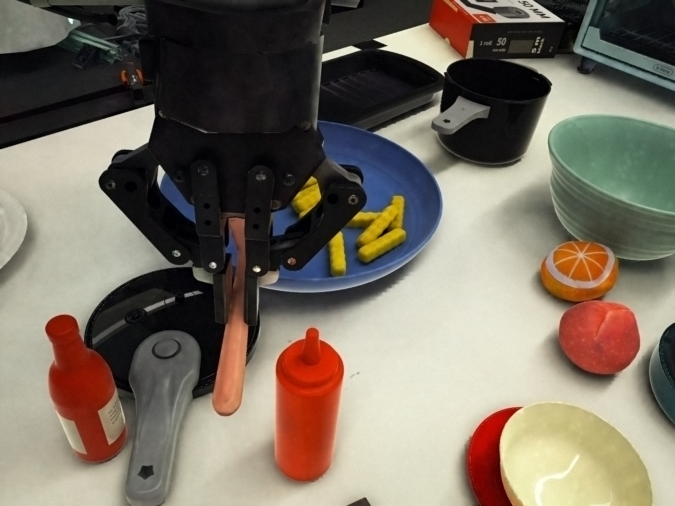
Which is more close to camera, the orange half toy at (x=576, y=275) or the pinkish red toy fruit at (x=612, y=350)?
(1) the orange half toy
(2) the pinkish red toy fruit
(2)

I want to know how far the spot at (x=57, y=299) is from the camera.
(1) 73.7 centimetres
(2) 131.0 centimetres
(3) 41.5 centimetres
(3)

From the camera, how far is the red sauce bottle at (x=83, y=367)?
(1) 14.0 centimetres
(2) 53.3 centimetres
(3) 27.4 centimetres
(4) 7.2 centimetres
(3)

